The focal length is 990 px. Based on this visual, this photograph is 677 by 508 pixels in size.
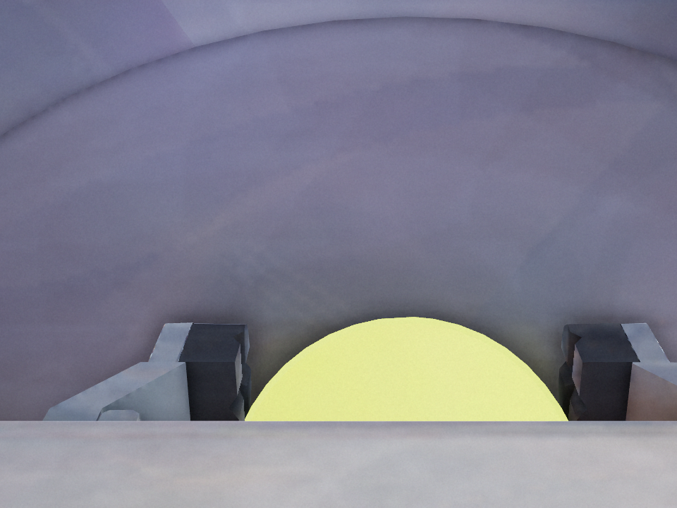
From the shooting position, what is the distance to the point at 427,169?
17.8 centimetres

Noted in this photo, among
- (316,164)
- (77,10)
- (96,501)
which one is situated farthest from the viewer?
(316,164)

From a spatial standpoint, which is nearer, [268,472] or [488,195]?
[268,472]

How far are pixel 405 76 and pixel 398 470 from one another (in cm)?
7.8

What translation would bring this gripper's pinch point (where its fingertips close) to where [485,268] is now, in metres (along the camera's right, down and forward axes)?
(0.015, -0.016, 0.001)

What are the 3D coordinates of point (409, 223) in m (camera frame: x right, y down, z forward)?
(0.013, -0.006, 0.182)

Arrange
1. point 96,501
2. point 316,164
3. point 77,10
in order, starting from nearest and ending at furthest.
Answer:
point 96,501 → point 77,10 → point 316,164

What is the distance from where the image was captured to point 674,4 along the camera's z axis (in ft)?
0.507

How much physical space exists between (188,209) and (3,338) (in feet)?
0.151

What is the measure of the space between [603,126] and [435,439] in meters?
0.076

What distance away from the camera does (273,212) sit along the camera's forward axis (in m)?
0.182

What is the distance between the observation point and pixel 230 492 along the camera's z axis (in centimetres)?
11.6

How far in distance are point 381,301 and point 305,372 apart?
22mm

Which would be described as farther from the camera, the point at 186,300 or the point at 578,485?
the point at 186,300

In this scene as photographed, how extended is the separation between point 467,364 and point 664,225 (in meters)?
0.045

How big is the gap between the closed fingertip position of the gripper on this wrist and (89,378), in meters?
0.063

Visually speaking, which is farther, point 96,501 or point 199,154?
point 199,154

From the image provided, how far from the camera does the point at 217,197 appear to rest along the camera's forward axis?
0.181 meters

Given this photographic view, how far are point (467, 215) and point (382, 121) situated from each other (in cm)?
2.4

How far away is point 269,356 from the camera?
0.635ft

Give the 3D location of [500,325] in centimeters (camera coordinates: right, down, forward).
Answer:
(3.1, 1.4, 18.9)

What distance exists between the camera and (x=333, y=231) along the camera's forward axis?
183mm

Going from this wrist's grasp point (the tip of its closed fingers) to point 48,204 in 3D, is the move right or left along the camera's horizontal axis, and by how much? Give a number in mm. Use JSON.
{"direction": "left", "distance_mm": 65}

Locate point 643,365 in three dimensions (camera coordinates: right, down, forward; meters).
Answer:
(0.050, 0.018, 0.160)

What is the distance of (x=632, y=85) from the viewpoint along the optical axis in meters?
0.171

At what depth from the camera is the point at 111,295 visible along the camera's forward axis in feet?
0.622
